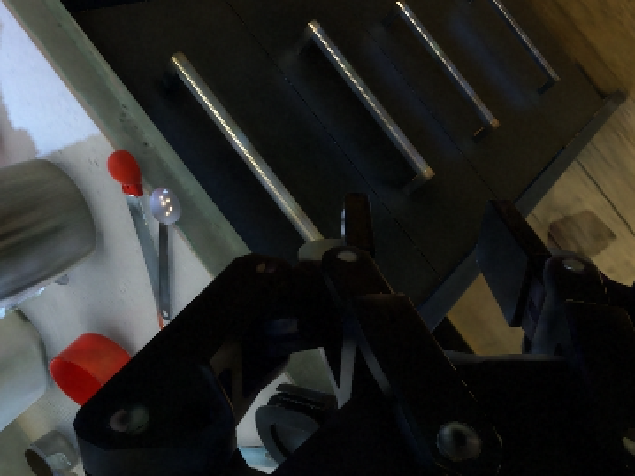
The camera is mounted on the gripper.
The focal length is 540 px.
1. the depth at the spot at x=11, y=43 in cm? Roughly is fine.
34 centimeters
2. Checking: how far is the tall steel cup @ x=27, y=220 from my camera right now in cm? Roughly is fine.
33 centimeters
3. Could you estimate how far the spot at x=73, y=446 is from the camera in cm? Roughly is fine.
64 centimeters
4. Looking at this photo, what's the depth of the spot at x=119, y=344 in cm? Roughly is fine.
44 centimeters
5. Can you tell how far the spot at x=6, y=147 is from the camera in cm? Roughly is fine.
40 centimeters
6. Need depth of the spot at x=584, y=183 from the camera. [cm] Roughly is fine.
106 centimeters
